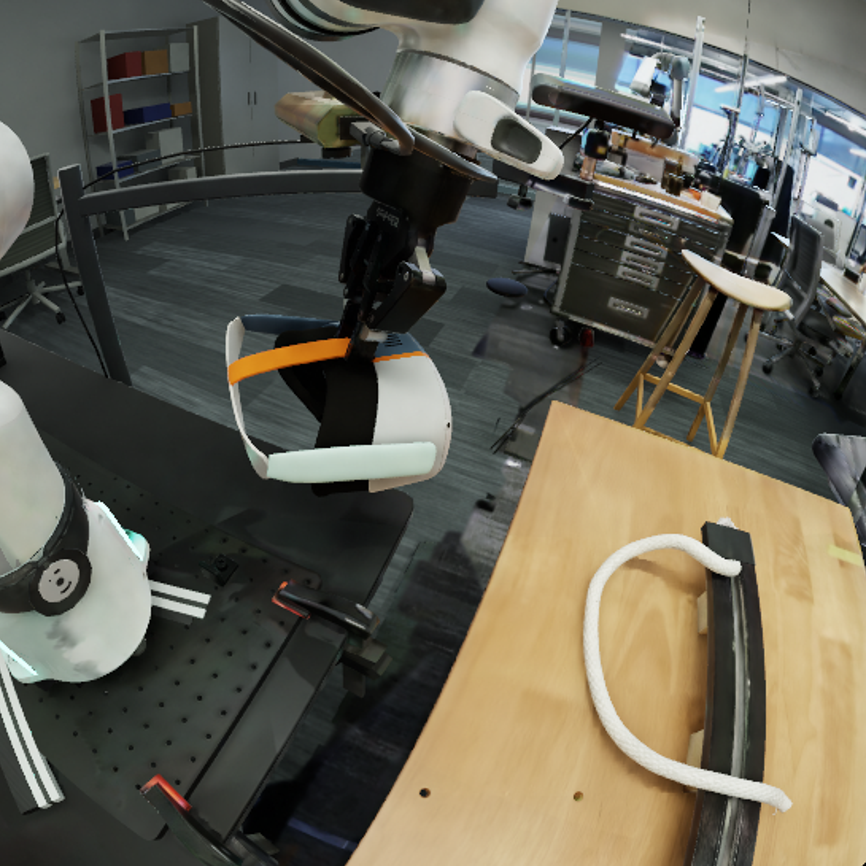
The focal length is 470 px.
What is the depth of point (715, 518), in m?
0.49
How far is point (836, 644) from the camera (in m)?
0.32
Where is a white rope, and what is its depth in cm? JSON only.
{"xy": [593, 596], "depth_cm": 40.2}
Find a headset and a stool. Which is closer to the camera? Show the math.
Headset: pixel (407, 404), depth ≈ 34.4 cm
Stool: pixel (731, 282), depth ≈ 112.0 cm
Depths: 34.4 < 112.0
Closer: headset
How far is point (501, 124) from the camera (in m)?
0.23
